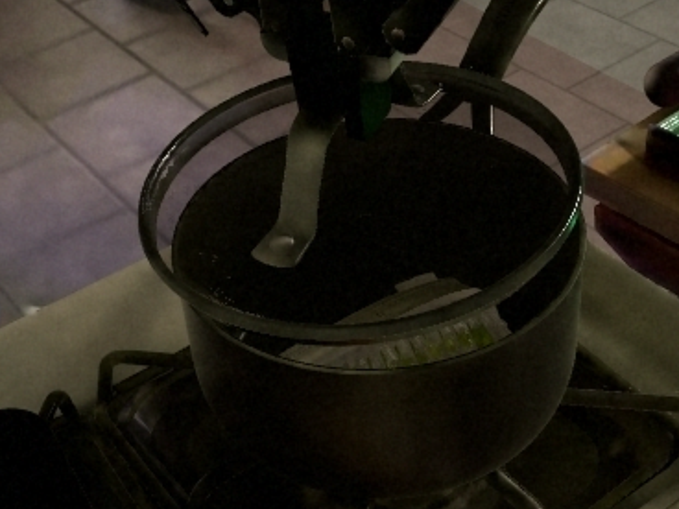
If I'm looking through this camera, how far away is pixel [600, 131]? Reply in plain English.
It's about 2.274m away.
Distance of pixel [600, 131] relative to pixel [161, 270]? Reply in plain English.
That's roughly 1.995m.
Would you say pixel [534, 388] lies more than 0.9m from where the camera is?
no
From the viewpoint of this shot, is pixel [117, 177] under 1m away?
no
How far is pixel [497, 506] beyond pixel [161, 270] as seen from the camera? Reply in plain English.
About 0.123m.
